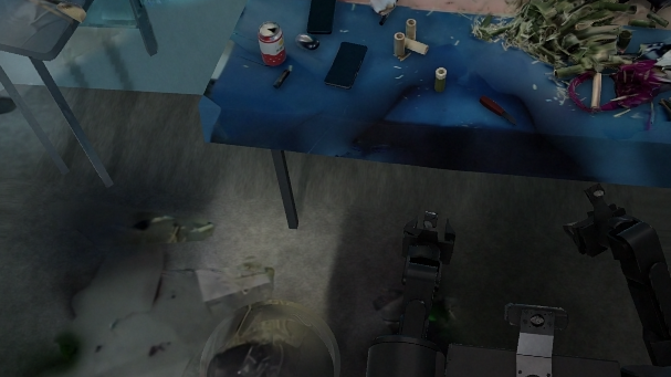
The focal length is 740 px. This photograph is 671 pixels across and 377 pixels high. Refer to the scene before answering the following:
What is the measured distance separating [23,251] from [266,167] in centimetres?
91.5

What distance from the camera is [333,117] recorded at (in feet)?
6.196

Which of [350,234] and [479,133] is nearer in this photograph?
[479,133]

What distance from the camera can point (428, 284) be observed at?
147.4 centimetres

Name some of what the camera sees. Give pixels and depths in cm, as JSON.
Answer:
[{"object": "black smartphone", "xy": [345, 73], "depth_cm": 195.3}]

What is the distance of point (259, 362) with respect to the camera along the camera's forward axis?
2332 mm

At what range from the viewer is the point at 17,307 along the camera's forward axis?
2494mm

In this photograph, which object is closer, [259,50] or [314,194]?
[259,50]

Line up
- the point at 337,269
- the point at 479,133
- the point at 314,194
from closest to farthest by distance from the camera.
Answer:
the point at 479,133 < the point at 337,269 < the point at 314,194

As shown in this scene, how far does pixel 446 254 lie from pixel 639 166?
614 millimetres

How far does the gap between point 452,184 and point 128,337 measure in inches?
48.37

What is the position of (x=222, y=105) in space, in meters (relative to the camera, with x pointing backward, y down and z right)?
(-1.930, -0.218, -0.296)

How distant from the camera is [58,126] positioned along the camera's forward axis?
290.8 cm

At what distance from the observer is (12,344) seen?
2.424 metres

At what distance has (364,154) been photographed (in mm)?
1939

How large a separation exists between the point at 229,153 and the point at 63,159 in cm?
64.5

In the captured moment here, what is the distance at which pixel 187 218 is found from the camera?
264.3cm

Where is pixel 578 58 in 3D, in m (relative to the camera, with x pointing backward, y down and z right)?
(-1.912, -0.336, 0.626)
